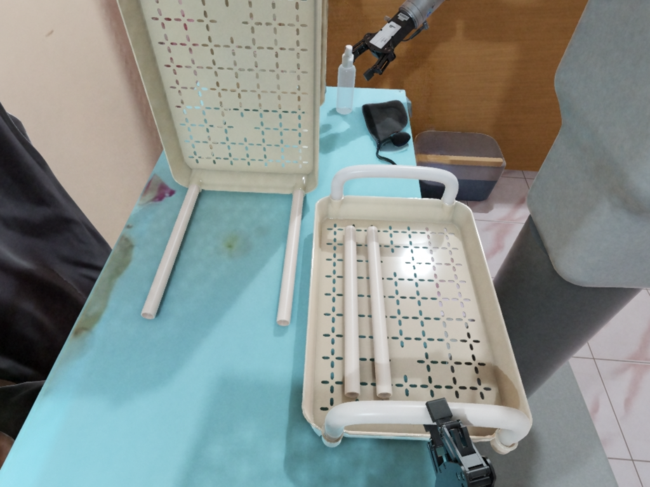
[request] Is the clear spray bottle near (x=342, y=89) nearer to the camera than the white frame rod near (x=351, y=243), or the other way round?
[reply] white frame rod
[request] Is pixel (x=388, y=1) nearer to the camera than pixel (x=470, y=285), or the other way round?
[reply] pixel (x=470, y=285)
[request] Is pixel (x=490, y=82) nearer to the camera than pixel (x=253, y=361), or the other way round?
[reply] pixel (x=253, y=361)
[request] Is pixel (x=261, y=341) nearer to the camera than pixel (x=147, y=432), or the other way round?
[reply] pixel (x=147, y=432)
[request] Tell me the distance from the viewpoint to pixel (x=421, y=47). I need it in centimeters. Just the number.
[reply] 161.2
